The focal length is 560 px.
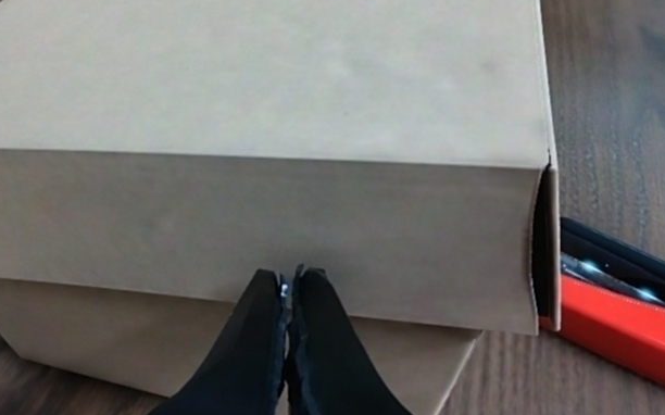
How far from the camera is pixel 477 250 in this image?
87mm

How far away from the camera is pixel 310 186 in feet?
0.277

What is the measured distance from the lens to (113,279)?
11.5 centimetres

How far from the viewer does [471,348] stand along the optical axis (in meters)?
0.114

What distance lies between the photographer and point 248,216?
9.2 centimetres

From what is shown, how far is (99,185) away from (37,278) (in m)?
0.043

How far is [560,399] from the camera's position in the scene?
0.197m

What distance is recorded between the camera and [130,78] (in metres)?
0.103

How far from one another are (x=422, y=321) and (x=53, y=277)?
0.264 ft

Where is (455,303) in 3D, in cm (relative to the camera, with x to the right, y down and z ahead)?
(2.0, 1.6, 9.7)

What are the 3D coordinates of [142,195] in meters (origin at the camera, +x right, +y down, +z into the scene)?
(-0.033, -0.002, 0.095)

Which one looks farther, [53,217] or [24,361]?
[24,361]

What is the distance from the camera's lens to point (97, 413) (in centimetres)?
17.5

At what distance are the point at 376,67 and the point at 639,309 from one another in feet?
0.494

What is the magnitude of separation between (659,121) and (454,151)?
0.267 meters

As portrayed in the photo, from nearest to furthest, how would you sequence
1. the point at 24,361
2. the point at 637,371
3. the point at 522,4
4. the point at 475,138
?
the point at 475,138 → the point at 522,4 → the point at 24,361 → the point at 637,371

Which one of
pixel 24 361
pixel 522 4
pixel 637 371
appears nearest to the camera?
pixel 522 4

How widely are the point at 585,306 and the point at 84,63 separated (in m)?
0.172

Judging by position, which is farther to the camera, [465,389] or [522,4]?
[465,389]

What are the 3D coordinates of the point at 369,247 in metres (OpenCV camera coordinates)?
(0.006, 0.006, 0.091)

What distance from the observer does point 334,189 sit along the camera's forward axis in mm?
84

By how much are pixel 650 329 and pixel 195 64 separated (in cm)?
16.9

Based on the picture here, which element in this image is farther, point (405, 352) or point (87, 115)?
point (405, 352)
